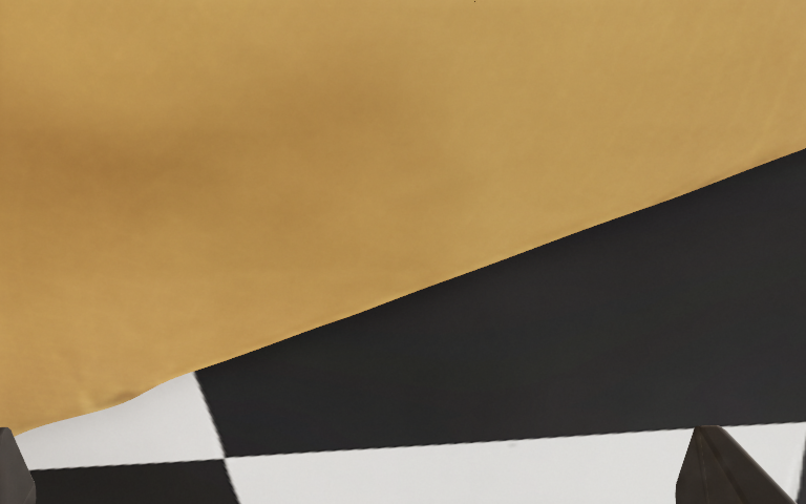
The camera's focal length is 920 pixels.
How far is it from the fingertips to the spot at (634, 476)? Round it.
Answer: About 5in
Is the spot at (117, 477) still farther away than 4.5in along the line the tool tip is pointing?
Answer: No
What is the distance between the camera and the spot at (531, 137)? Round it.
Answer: About 6in
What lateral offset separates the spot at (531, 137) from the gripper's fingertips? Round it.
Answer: Right by 1in
